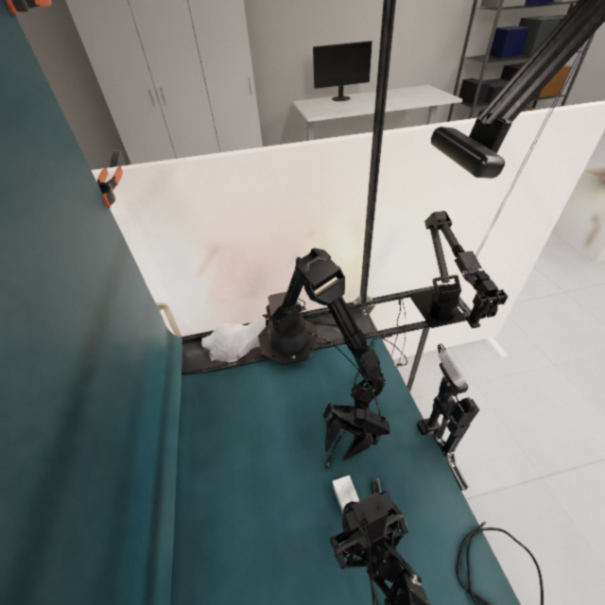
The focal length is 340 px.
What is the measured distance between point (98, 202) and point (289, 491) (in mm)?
846

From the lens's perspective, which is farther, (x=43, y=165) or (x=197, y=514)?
(x=197, y=514)

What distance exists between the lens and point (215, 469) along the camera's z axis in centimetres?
90.0

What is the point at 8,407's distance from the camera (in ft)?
1.379

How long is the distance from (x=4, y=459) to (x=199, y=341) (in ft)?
2.736

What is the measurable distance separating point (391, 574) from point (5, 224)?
31.90 inches

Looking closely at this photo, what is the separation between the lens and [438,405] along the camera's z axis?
2.732 feet

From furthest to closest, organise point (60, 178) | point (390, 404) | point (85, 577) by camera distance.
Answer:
point (390, 404) > point (60, 178) > point (85, 577)

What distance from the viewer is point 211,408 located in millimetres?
1030

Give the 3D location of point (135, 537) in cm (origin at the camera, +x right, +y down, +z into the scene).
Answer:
(-33.1, 46.6, 67.1)

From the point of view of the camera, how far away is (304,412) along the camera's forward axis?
1004 millimetres

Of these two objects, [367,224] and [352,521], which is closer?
[352,521]

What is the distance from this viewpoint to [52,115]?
668 mm

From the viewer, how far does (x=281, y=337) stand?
42.39 inches

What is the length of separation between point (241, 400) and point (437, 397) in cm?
56.6

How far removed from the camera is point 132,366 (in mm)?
819

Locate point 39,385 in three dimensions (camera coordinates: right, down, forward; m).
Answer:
(-0.375, 0.118, 0.482)
